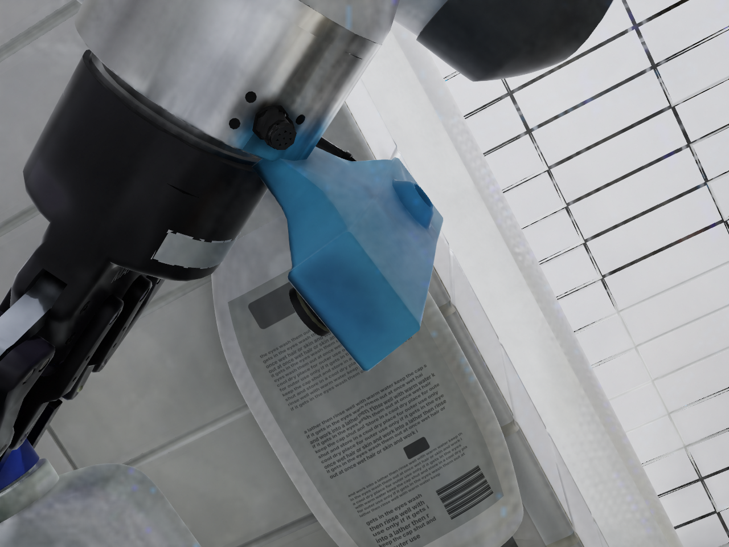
Depth estimate for point (86, 92), please.
Answer: That's 26.2 centimetres.
camera to point (728, 123) distance pls
Answer: Roughly 144.8 centimetres.
Of the two, point (40, 394) and point (527, 110), which one is farther back?
Answer: Point (527, 110) is more distant.
How far back from the lens is point (18, 453)?
Answer: About 33.4 centimetres from the camera.
Estimate how far from the lens point (195, 237) is.
Answer: It's 27.7 centimetres away.
Need depth of point (726, 86) from the camera.
Answer: I'd estimate 143.3 centimetres.
